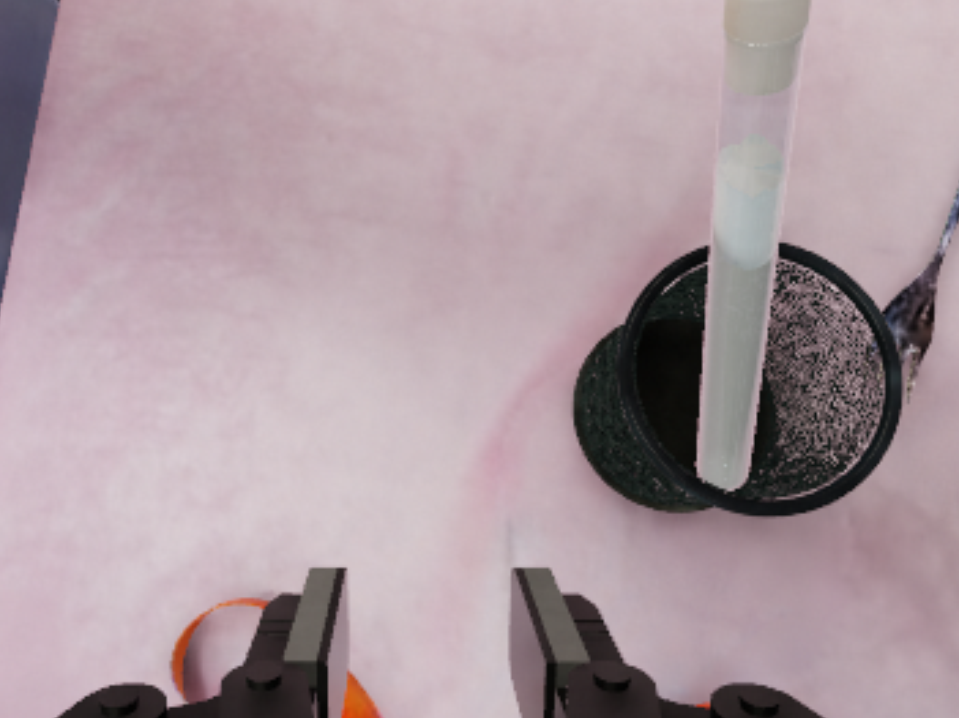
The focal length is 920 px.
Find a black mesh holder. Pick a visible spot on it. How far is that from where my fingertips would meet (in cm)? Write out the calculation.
Where the fingertips would meet: at (429, 630), depth ≈ 16.6 cm
Black mesh holder: at (662, 342), depth ≈ 39.4 cm
Forward = object depth − fingertip depth = 39.4 − 16.6 = 22.8 cm
Right of the fingertips ≈ 10.6 cm
Down from the fingertips ≈ -5.7 cm
Distance = √(forward² + right² + down²) = √(22.8² + 10.6² + (-5.7)²) = 25.8 cm
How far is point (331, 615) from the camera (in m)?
0.15
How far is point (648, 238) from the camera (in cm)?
40.7
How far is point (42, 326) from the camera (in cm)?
40.2
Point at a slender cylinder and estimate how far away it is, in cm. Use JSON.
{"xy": [755, 69], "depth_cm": 23.7}
